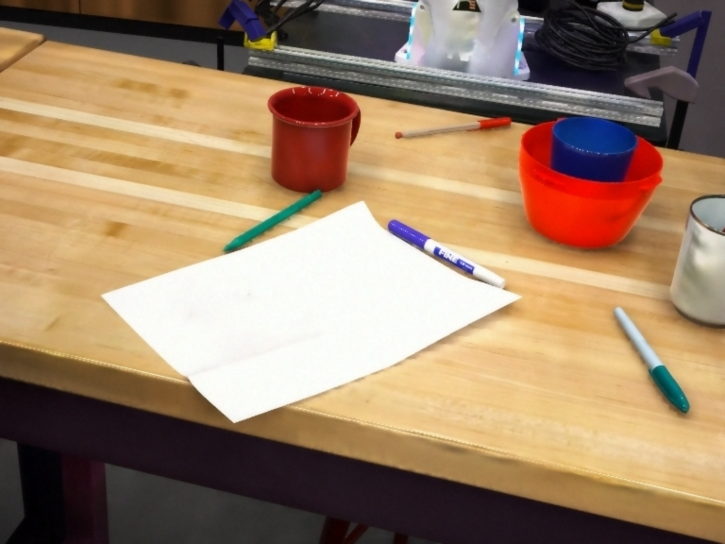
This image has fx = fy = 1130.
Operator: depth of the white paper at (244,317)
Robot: About 0.945 metres
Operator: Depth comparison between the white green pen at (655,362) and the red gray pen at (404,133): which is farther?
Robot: The red gray pen
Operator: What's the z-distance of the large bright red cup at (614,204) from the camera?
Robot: About 1.043 metres
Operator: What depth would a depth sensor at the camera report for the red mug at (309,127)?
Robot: About 1.097 metres
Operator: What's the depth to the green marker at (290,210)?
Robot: About 1.094 metres
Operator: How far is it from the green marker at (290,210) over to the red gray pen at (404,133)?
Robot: About 0.228 metres
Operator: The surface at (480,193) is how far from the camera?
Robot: About 1.172 metres
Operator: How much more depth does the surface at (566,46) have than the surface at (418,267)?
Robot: About 0.565 metres
